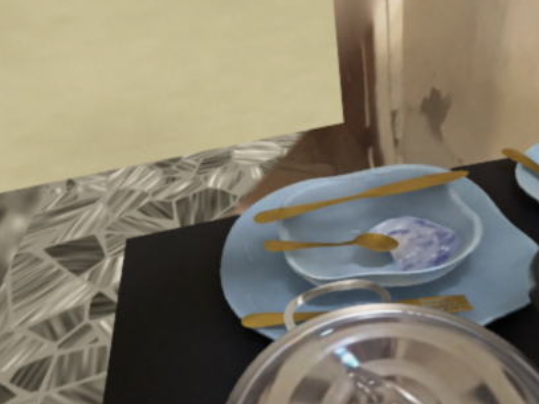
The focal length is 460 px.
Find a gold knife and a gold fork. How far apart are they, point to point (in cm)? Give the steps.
Gold knife: at (395, 187), depth ≈ 44.0 cm
Gold fork: at (452, 300), depth ≈ 36.1 cm
Offset across the image ≈ 9.7 cm
Depth offset = 44.0 - 36.1 = 7.9 cm
Total distance = √(offset across the image² + depth offset²) = √(9.7² + 7.9²) = 12.5 cm
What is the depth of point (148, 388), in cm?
33.9
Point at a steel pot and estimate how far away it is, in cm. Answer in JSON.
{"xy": [386, 300], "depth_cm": 31.4}
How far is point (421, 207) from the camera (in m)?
0.457
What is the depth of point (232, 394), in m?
0.258
